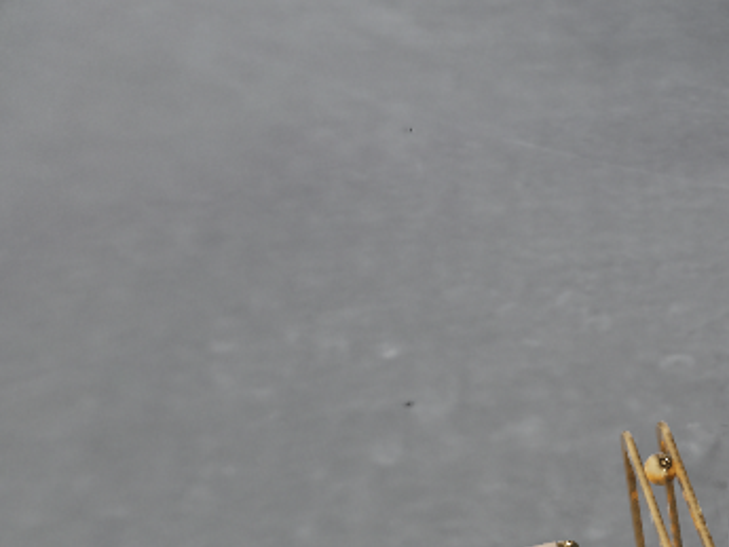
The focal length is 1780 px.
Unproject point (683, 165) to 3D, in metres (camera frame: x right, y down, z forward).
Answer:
(0.170, -0.057, 0.945)

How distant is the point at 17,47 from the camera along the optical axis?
1.153m

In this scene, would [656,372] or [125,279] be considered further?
[125,279]

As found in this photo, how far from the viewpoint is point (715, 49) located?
102.5cm

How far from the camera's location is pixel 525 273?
898 millimetres

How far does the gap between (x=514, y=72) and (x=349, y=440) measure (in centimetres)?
30.5

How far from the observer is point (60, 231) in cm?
99.0

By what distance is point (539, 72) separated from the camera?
1036mm

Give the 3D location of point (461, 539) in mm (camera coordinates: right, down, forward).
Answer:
(42, 115, 766)

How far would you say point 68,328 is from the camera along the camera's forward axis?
923 mm

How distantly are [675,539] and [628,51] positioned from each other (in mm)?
497

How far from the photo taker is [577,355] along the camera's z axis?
844 mm

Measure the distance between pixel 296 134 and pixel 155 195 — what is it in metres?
0.090

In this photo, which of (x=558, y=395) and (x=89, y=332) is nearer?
(x=558, y=395)

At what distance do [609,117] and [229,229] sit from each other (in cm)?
22.0

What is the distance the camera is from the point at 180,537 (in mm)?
795

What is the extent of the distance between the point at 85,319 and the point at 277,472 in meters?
0.165

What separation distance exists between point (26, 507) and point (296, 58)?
377 mm

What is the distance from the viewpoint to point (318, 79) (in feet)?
3.511

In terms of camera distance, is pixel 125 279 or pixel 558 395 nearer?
pixel 558 395

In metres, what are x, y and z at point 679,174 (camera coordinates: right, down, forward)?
(0.166, -0.053, 0.940)
